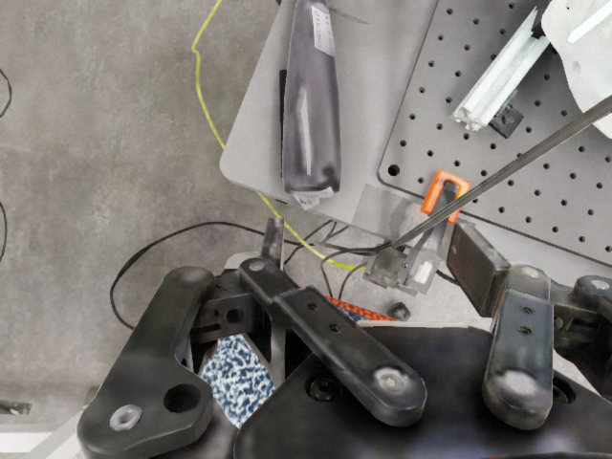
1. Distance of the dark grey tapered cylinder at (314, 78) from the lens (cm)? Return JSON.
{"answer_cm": 30.5}
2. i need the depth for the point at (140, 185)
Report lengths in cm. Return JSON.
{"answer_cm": 107.7}
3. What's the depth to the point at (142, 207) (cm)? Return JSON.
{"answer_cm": 107.5}
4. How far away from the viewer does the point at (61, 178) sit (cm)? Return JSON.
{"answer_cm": 107.0}
